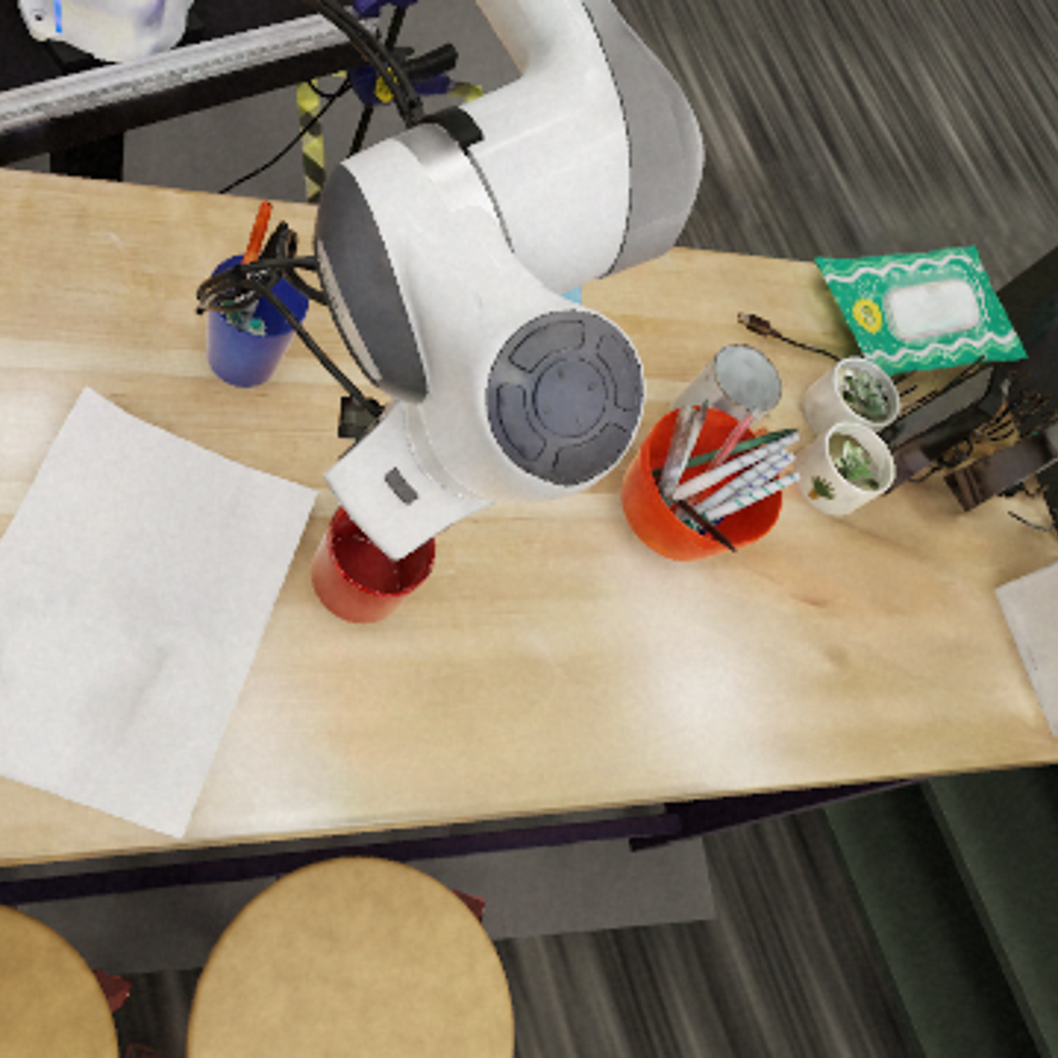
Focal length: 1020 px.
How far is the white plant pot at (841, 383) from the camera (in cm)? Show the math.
Real size ≈ 9.7 cm
Edges: (803, 401), (895, 391)
Size in pixels = √((895 - 803)² + (401 - 391)²) = 93 px
Depth = focal length · real size / size in pixels = 1020 · 9.7 / 93 = 106.4 cm
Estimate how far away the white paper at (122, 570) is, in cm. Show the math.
Real size ≈ 29.0 cm
Edges: (36, 787), (176, 437)
Size in pixels = √((176 - 36)² + (787 - 437)²) = 377 px
Depth = focal length · real size / size in pixels = 1020 · 29.0 / 377 = 78.5 cm
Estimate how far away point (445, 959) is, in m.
1.063
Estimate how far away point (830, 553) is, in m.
1.021
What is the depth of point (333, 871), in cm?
106.3
